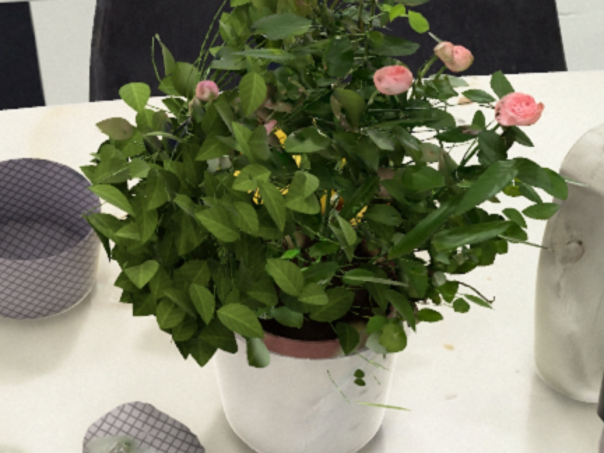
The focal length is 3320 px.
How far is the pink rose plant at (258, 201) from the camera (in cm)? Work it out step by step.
Actual span: about 27.1 cm
Edge pixels: (120, 266), (510, 83)
Span in the image = sqrt((510 - 120)^2 + (266 - 83)^2) = 431 px
Distance from the camera = focal length * actual span / span in the image = 3320 * 27.1 / 431 = 208.8 cm
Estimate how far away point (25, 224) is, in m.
2.39
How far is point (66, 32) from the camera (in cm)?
367.9
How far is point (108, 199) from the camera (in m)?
2.09
